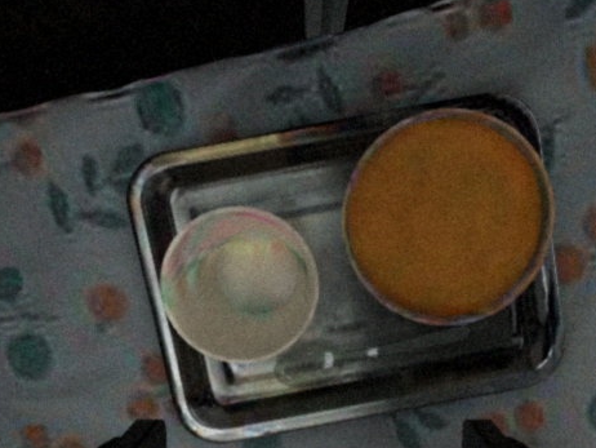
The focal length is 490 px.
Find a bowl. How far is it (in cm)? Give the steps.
Position in the image: (514, 293)
Edge pixels: (448, 108), (448, 325)
Apparent size = 325 − 108 = 217 px
Actual size ≈ 11.9 cm
Distance = focal length × actual size ÷ apparent size = 490 × 11.9 ÷ 217 = 26.9 cm
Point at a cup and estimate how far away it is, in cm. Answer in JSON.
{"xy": [222, 288], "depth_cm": 31.9}
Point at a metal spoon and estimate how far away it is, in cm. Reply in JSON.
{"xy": [317, 372], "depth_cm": 33.1}
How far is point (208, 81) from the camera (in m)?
0.308
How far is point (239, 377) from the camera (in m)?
0.333
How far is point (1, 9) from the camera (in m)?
0.403
